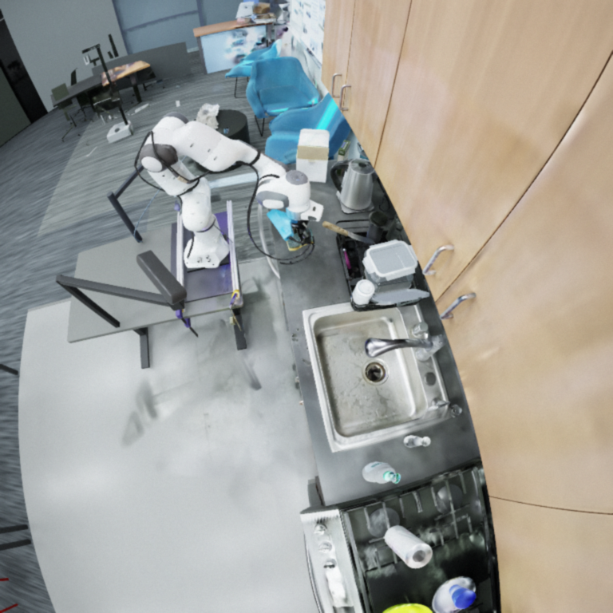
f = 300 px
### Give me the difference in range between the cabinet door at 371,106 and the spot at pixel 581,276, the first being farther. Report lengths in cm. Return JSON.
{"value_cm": 46.6}

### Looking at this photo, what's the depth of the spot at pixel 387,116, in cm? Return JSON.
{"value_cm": 65.3}

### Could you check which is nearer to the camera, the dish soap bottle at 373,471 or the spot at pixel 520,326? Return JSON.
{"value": "spot at pixel 520,326"}

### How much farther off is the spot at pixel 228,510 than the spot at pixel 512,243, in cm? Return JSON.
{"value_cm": 117.7}

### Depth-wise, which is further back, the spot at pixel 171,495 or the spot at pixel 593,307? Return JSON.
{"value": "spot at pixel 171,495"}

